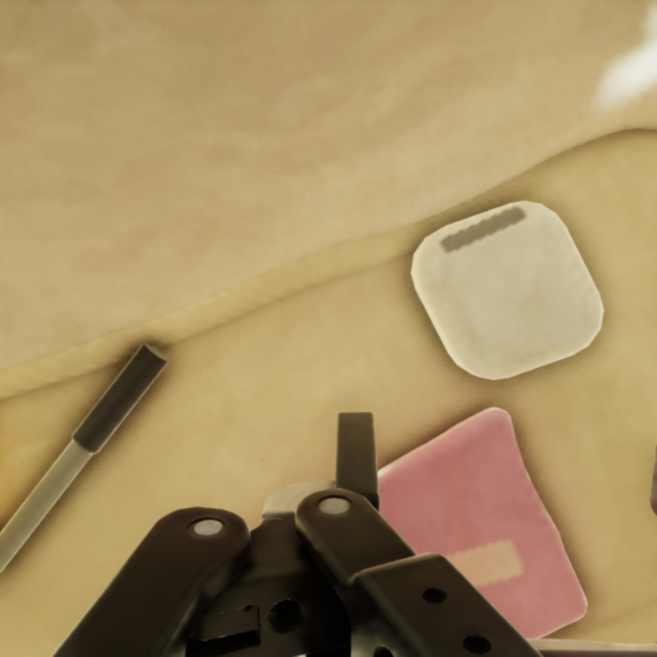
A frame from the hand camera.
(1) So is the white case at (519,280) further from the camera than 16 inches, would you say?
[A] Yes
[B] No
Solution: [B]
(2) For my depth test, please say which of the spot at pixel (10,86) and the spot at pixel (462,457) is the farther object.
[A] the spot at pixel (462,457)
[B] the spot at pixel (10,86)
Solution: [A]
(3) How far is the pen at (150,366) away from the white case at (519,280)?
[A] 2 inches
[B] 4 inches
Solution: [B]
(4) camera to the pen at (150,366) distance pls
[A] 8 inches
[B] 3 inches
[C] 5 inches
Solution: [A]
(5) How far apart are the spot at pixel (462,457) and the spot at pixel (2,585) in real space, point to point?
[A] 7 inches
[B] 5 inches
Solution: [B]
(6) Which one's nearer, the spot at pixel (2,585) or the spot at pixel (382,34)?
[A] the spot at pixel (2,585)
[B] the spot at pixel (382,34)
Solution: [B]
